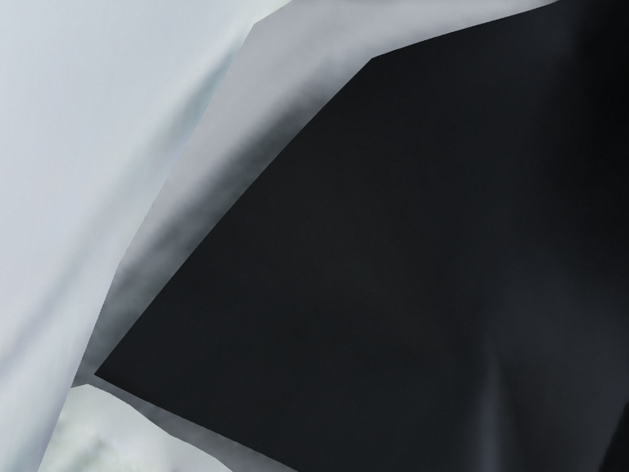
(1) How far does the spot at pixel 70,213 lie from the point of view of this shot? Use a full sentence.
Solution: From the lens, the spot at pixel 70,213 is about 388 millimeters away.
(2) what is distance between the spot at pixel 225,61 and the spot at pixel 468,236
Use a full sentence.
Solution: The distance separating the spot at pixel 225,61 and the spot at pixel 468,236 is roughly 84 millimeters.
(3) What distance is there between the spot at pixel 310,436 and the spot at pixel 70,213? Use a full sentence.
Solution: Going straight from the spot at pixel 310,436 to the spot at pixel 70,213 covers 77 millimeters.
